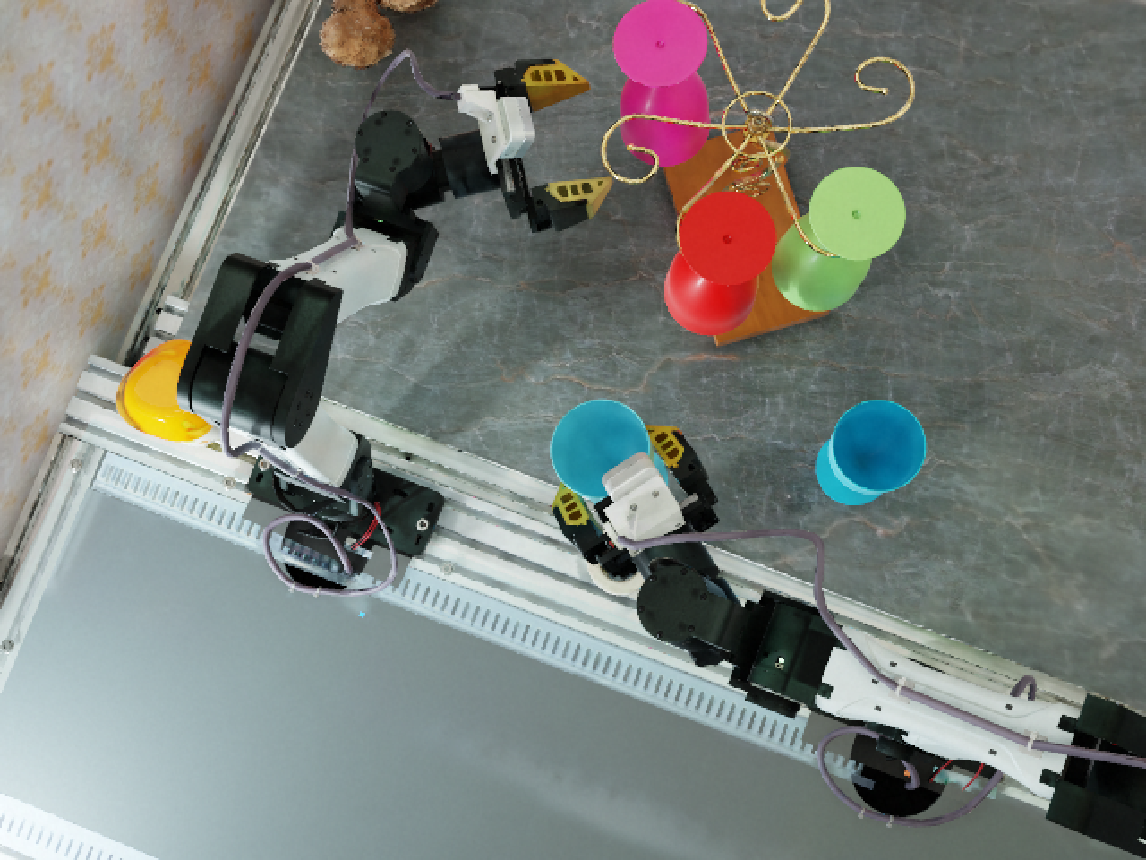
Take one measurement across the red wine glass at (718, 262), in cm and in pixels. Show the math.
Physical size ≈ 6.4 cm
Edges: (680, 250), (759, 276)
Size in the image = √((759 - 680)² + (276 - 250)²) = 83 px
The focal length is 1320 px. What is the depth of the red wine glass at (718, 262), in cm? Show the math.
Depth = focal length × physical size / size in the image = 1320 × 6.4 / 83 = 101.8 cm
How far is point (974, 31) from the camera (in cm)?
139.8
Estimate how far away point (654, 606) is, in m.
0.979
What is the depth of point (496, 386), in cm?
137.6
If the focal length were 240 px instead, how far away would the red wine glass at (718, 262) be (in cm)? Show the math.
Depth = focal length × physical size / size in the image = 240 × 6.4 / 83 = 18.5 cm
